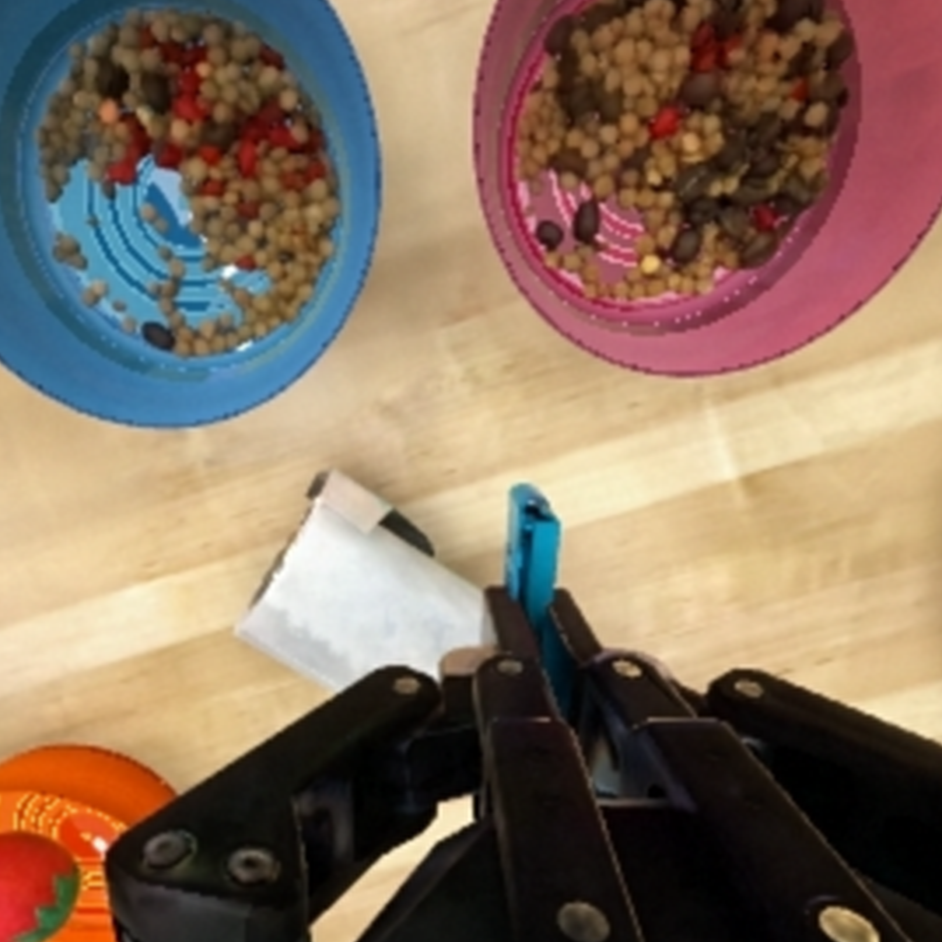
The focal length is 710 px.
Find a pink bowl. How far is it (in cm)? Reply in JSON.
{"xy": [908, 106], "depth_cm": 18.2}
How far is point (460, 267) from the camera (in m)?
0.223
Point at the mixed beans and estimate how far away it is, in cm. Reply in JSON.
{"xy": [660, 155], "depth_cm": 20.3}
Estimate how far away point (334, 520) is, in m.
0.210
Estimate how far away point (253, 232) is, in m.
0.214
